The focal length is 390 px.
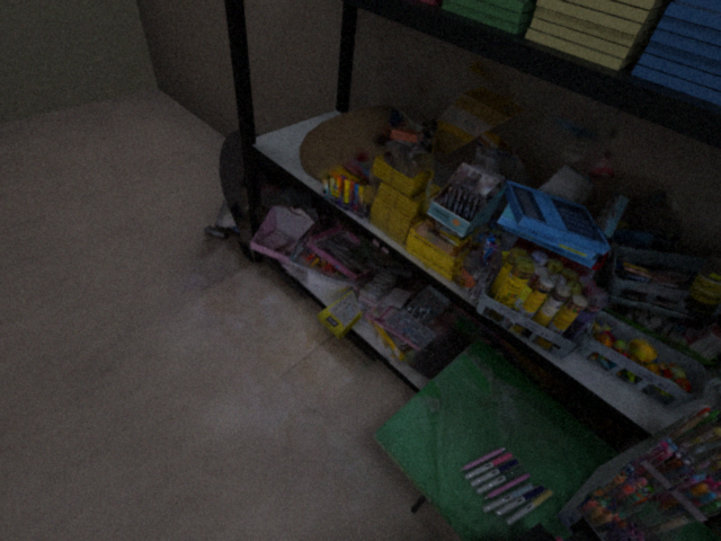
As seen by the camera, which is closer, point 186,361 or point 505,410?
point 505,410

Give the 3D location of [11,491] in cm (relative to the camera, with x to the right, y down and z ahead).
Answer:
(-108.4, 68.8, 122.3)

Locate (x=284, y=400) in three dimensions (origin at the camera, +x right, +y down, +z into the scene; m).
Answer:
(-0.294, 0.503, 1.521)

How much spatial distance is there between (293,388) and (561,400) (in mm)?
982

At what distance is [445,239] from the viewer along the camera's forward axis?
3.560 ft

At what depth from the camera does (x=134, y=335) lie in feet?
5.38

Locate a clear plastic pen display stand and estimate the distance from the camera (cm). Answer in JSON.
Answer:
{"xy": [674, 493], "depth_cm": 73.2}

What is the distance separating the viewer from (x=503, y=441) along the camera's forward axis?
99.5 cm

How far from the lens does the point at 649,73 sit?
0.62 metres

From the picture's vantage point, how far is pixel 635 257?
105.2 cm

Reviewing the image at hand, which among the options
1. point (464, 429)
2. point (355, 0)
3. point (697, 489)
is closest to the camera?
point (697, 489)

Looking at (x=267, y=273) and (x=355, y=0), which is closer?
(x=355, y=0)

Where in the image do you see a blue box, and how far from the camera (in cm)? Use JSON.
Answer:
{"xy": [571, 189], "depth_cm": 102.1}

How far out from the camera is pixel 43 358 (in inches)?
60.13

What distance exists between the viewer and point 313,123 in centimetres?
167.2

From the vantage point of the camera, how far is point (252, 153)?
152.0 cm

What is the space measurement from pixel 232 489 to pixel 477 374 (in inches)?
34.72

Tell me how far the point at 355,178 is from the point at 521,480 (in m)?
0.96

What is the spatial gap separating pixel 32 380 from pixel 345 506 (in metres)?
1.24
